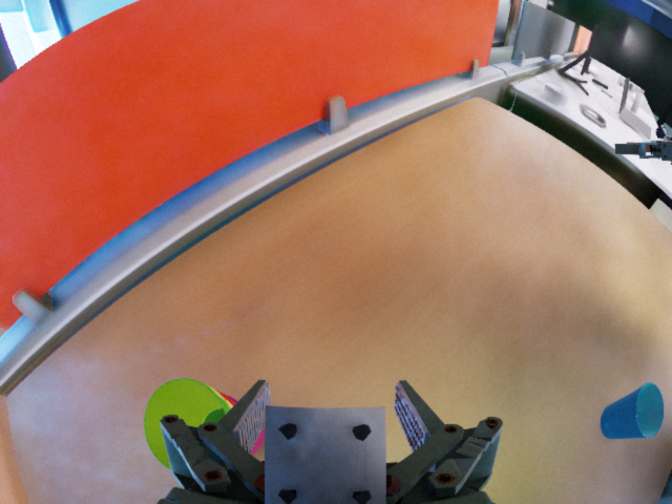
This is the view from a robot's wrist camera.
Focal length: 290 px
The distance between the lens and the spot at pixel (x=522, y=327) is 34.8 centimetres.
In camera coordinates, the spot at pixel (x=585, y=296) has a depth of 36.4 centimetres.
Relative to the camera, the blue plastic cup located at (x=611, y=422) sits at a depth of 21.6 centimetres.
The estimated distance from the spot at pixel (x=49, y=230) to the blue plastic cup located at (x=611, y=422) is 84.5 centimetres.
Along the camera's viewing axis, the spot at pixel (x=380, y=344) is 35.0 centimetres out.
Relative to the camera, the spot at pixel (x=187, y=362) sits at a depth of 33.8 centimetres.
